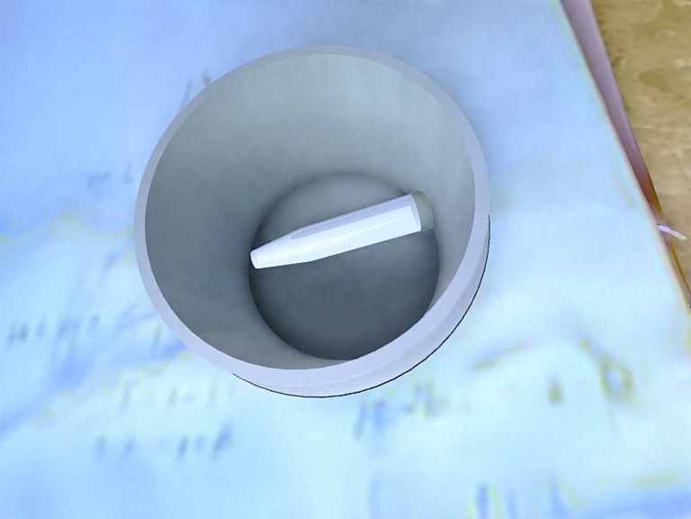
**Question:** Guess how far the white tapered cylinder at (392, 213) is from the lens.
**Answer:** 3.4 inches

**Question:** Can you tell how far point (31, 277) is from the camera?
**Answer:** 4.4 inches

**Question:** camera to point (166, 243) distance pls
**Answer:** 2.5 inches

